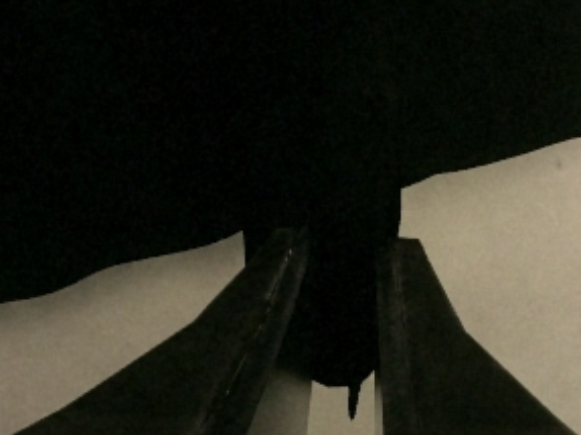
Comparing the surface at <557, 187> and the surface at <5, 31>, the more distant object is the surface at <557, 187>.
The camera sees the surface at <492, 134> at a depth of 35.7 centimetres.
The z-distance from the camera to the surface at <470, 342> is 10.4 centimetres.
The 3D distance between the surface at <470, 342> and the surface at <369, 13> comes to 5.4 centimetres.
The range from the camera to the surface at <369, 13> is 14.3 centimetres.
As for the surface at <284, 77> and the surface at <472, 112>, the farther away is the surface at <472, 112>.
The distance from the surface at <492, 134> to the surface at <5, 31> is 15.8 centimetres.
Between the surface at <472, 112> and the surface at <284, 77>, the distance is 14.3 centimetres.
